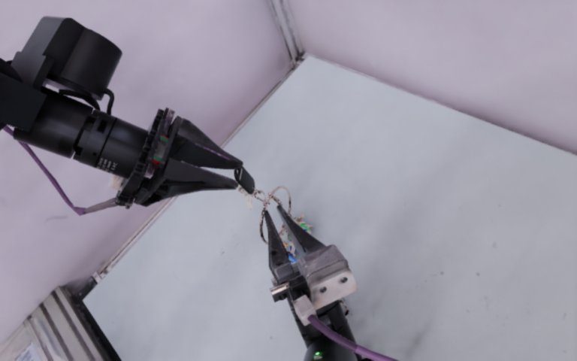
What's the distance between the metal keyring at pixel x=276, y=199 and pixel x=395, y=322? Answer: About 24.6 cm.
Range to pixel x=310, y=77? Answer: About 77.3 cm.
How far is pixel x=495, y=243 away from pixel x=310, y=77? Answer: About 48.9 cm.
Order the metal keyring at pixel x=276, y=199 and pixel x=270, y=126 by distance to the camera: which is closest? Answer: The metal keyring at pixel x=276, y=199.
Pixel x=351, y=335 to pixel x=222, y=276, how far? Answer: About 28.0 cm.
